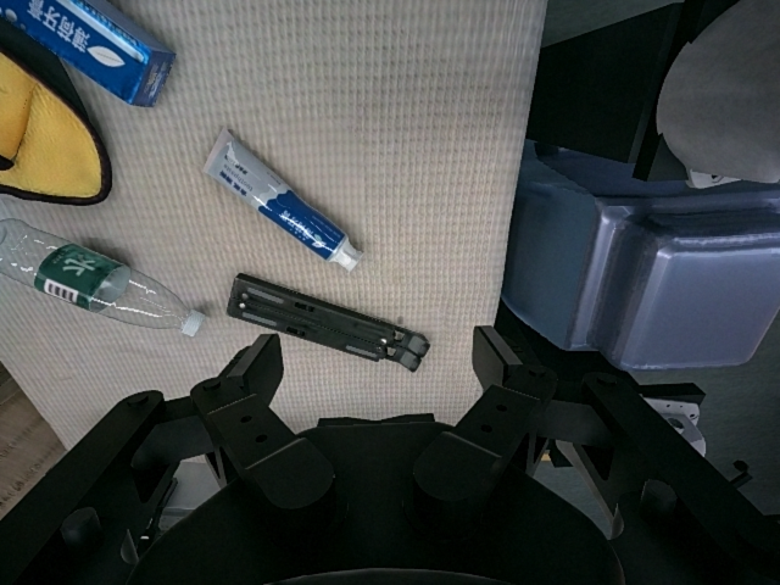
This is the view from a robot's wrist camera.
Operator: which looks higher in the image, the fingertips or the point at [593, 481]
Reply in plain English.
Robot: The fingertips are higher in the image.
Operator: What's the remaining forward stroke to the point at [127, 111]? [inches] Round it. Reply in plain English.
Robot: I'd say 10 inches.
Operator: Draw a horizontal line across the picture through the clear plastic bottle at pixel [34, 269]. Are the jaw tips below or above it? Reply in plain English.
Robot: The jaw tips appear below the clear plastic bottle at pixel [34, 269] in the picture.
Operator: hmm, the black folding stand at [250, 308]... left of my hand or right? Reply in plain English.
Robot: Easy: left.
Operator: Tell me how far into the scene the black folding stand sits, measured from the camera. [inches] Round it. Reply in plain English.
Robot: 17 inches, roughly.
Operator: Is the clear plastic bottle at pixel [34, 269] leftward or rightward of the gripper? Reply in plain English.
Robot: Easy: left.
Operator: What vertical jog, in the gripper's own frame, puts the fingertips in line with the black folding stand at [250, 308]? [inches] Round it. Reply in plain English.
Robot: It's 3 inches down in the gripper's frame.
